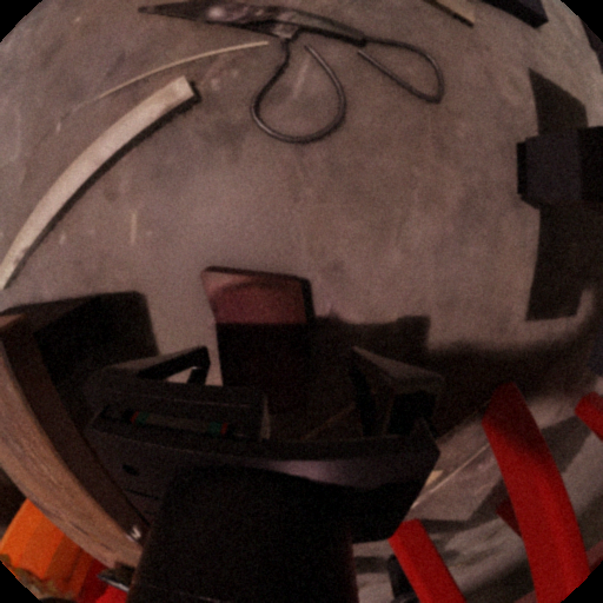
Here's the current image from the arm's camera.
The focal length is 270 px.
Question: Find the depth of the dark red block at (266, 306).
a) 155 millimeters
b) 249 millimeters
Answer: a

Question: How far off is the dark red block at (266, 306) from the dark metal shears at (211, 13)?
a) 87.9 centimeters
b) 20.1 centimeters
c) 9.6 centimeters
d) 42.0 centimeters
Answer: b

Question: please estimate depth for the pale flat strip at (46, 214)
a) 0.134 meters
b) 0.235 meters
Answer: a

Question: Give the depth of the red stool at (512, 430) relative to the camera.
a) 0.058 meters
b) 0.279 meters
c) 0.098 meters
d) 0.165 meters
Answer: d

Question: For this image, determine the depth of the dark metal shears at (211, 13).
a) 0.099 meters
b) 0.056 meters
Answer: a

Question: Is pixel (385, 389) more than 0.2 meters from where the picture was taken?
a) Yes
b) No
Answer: b

